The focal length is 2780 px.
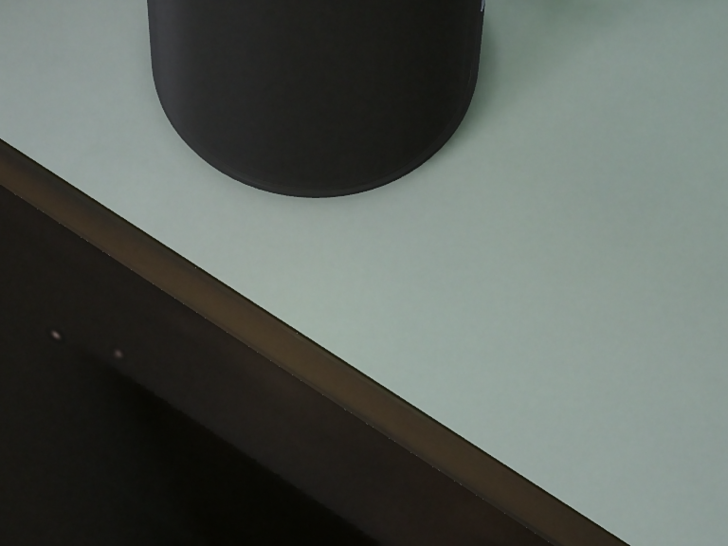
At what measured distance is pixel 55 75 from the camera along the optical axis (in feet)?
2.178

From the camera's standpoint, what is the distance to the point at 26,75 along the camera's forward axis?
2.177 ft

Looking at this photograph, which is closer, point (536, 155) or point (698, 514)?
point (698, 514)

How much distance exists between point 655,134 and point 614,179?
0.65 inches

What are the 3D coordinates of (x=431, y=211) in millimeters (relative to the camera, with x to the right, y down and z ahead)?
(16, -14, 646)

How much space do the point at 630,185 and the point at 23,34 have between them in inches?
5.92

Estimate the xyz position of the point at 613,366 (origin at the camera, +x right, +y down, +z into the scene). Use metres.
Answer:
(0.056, 0.021, 0.626)

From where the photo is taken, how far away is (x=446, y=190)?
649mm

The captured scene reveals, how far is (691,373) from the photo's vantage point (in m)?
0.625

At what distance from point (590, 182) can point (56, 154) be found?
0.411ft

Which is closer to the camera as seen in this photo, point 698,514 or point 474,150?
point 698,514

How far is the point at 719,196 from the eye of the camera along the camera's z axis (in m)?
0.650

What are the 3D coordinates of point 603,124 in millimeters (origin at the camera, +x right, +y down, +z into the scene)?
(57, -35, 660)

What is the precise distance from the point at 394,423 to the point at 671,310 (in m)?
0.068

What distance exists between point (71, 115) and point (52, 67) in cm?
1.5

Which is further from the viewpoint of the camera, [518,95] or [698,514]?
[518,95]

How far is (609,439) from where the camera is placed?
61.6cm

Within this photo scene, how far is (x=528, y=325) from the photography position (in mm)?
631

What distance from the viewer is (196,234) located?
641 mm

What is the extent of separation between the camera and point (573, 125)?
0.660m
